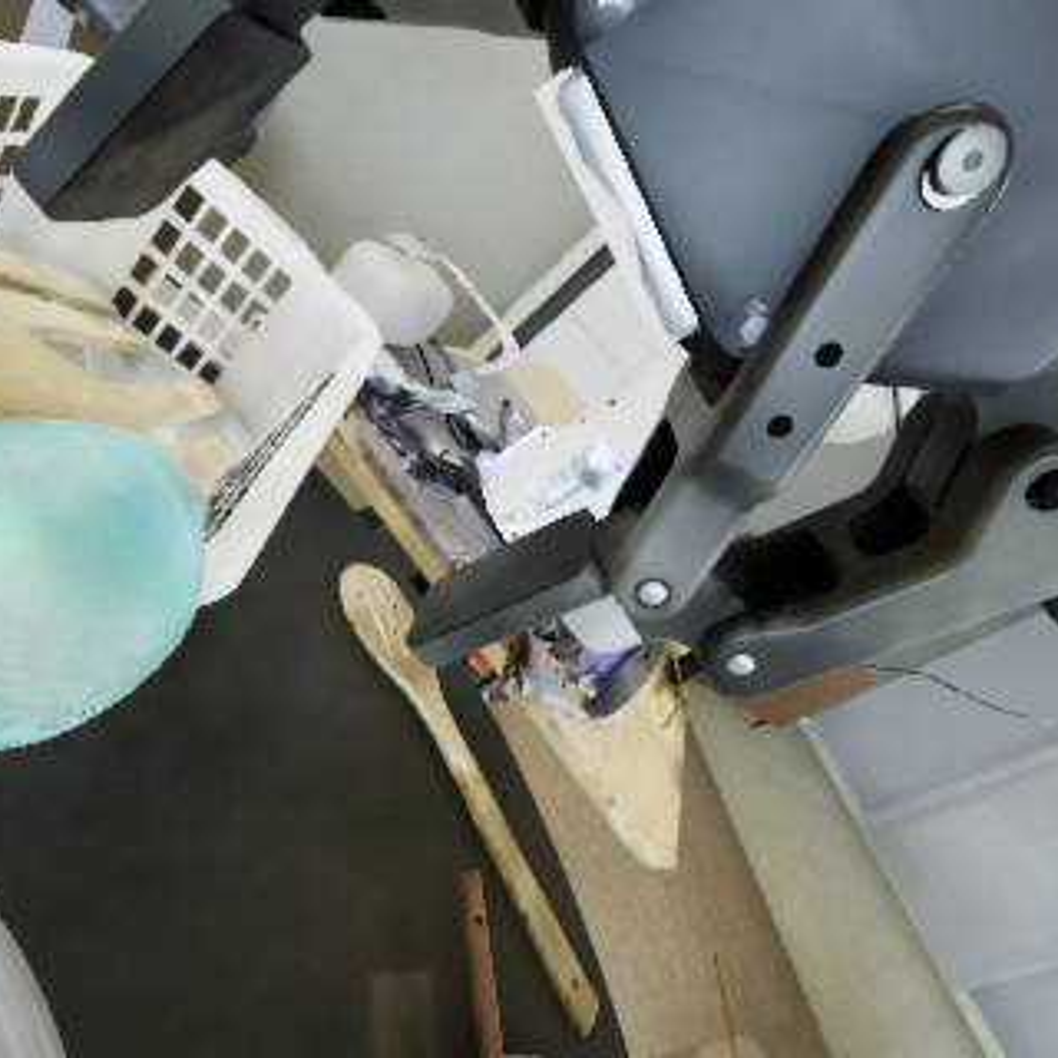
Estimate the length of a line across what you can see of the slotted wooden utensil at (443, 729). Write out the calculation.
Real size ≈ 30.2 cm
Endpoints: (352, 565), (598, 1007)
Size in pixels = √((598 − 352)² + (1007 − 565)²) = 506 px
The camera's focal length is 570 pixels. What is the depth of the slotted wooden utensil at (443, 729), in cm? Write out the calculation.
Distance = focal length × real size ÷ size in pixels = 570 × 30.2 ÷ 506 = 34.0 cm
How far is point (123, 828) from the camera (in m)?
0.21
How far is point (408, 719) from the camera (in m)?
0.35
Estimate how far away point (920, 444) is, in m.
0.09
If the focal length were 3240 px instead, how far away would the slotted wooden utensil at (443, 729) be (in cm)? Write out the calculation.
Distance = focal length × real size ÷ size in pixels = 3240 × 30.2 ÷ 506 = 193.4 cm
